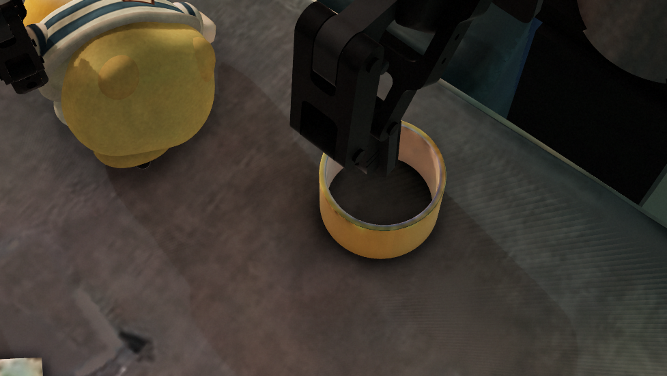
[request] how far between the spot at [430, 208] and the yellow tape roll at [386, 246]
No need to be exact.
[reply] roughly 4 cm
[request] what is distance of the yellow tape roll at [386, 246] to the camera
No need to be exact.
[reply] roughly 66 cm
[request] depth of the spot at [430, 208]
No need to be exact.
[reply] roughly 65 cm
